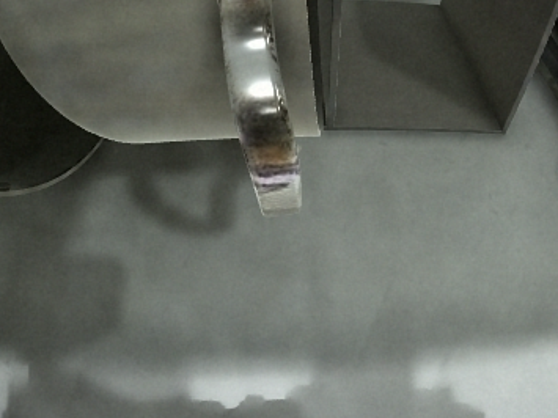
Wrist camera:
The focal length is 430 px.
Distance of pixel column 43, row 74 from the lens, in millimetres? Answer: 134 mm.
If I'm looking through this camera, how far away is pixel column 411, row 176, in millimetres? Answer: Pixel column 411, row 176 sits about 252 mm away.
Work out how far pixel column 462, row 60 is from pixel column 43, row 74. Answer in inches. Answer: They're about 11.8 in apart.
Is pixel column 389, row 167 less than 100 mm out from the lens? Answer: No.
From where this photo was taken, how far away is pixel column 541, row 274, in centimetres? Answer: About 20.9 cm.
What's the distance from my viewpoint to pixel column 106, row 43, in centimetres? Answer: The camera is 12.3 cm from pixel column 106, row 43.
